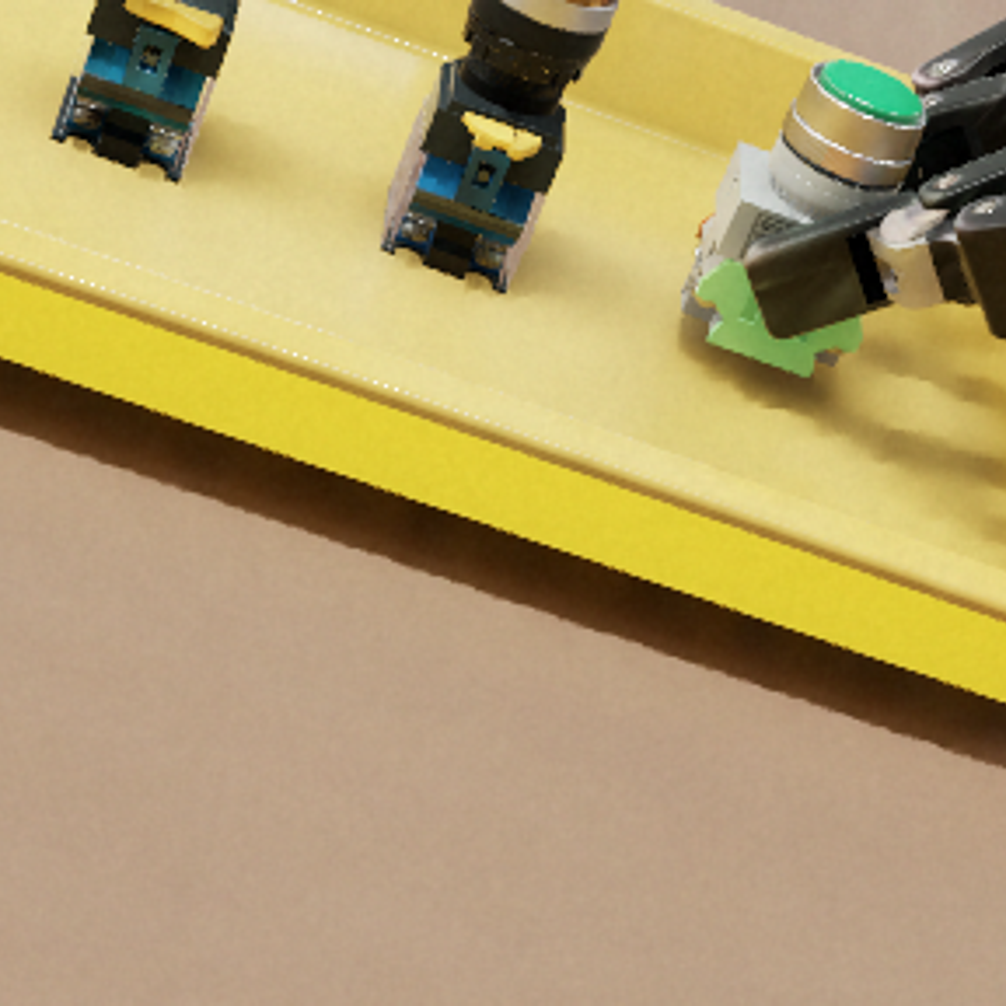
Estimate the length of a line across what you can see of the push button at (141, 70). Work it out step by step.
Physical size ≈ 2.9 cm
Endpoints: (80, 50), (212, 94)
Size in pixels = √((212 − 80)² + (94 − 50)²) = 139 px
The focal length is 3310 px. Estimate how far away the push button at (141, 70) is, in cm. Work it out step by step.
Depth = focal length × physical size ÷ size in pixels = 3310 × 2.9 ÷ 139 = 69.1 cm
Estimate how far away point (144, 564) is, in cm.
57.2
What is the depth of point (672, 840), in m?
0.558
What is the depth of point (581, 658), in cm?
59.8
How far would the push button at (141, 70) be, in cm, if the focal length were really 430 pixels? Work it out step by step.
Depth = focal length × physical size ÷ size in pixels = 430 × 2.9 ÷ 139 = 9.0 cm
